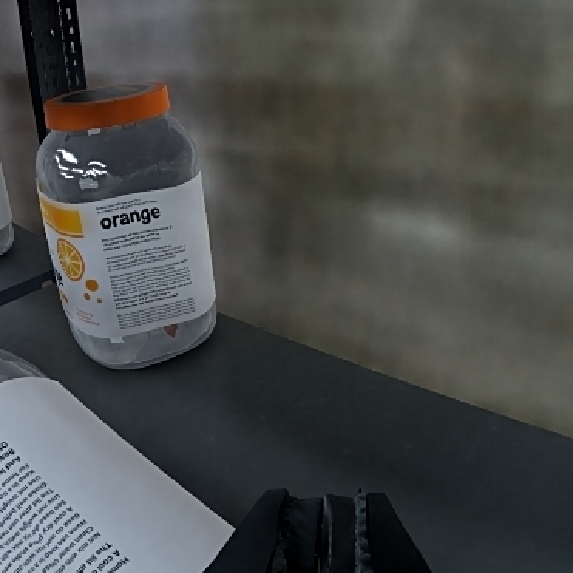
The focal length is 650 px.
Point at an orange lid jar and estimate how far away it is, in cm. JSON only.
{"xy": [108, 144], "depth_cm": 49.4}
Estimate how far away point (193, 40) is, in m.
1.10
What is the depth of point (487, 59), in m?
0.75
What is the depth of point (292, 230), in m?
1.08
